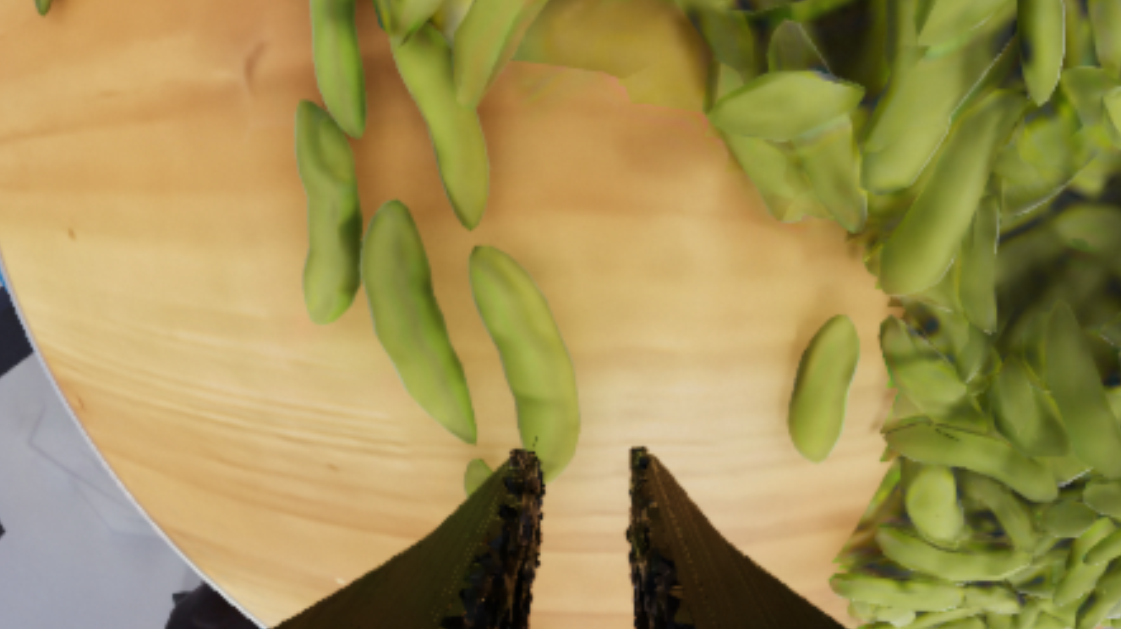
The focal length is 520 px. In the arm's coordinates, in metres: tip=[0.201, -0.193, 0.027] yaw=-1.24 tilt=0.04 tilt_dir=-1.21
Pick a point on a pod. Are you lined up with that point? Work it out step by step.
Pod: at (333, 176)
Going straight down, the gripper lands at: (583, 411)
Offset right in the image ≈ -0.043 m
Offset up in the image ≈ 0.055 m
Image right, in the arm's axes = (cos(yaw), sin(yaw)) = (cos(-1.24), sin(-1.24)) = (0.325, -0.946)
Image up, in the arm's axes = (-sin(yaw), cos(yaw)) = (0.946, 0.325)
Move = offset right × image right + offset up × image up = -0.043 × (0.325, -0.946) + 0.055 × (0.946, 0.325) = (0.038, 0.059) m
Goal = tip + move = (0.201, -0.193) + (0.038, 0.059) = (0.239, -0.134) m
Distance to move = √(0.038² + 0.059²) = 0.070 m
Lined up (within 0.02 m)? 0.070 ≥ 0.02, so no
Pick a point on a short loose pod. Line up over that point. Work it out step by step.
Short loose pod: at (820, 384)
Going straight down, the gripper lands at: (583, 411)
Offset right in the image ≈ 0.050 m
Offset up in the image ≈ 0.010 m
Image right, in the arm's axes = (cos(yaw), sin(yaw)) = (cos(-1.24), sin(-1.24)) = (0.325, -0.946)
Image up, in the arm's axes = (-sin(yaw), cos(yaw)) = (0.946, 0.325)
Move = offset right × image right + offset up × image up = 0.050 × (0.325, -0.946) + 0.010 × (0.946, 0.325) = (0.026, -0.044) m
Goal = tip + move = (0.201, -0.193) + (0.026, -0.044) = (0.227, -0.237) m
Distance to move = √(0.026² + (-0.044)²) = 0.051 m
Lined up before the move (within 0.02 m)? 0.051 ≥ 0.02, so no
